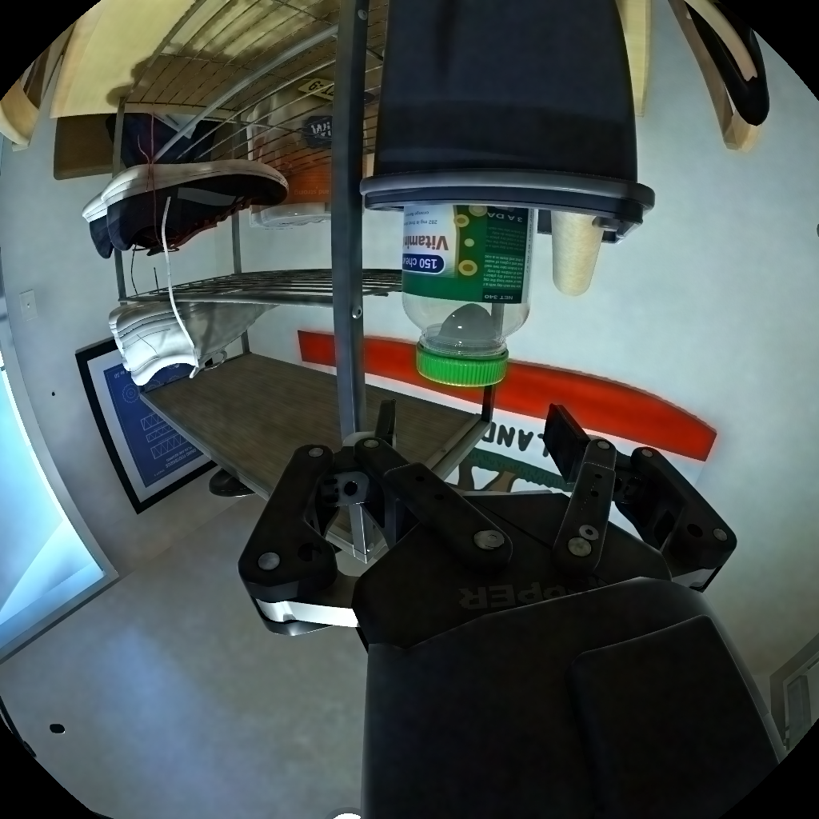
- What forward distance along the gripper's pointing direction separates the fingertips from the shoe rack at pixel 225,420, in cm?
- 28 centimetres
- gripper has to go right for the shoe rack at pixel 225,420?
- Nope
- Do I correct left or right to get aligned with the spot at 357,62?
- Left
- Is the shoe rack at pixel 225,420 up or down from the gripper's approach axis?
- Down
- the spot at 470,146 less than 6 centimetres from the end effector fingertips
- Nope
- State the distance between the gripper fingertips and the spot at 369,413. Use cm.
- 36 centimetres
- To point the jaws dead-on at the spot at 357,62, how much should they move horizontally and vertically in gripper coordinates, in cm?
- Left by 6 centimetres / up by 20 centimetres
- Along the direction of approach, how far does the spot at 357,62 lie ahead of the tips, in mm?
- 49 millimetres
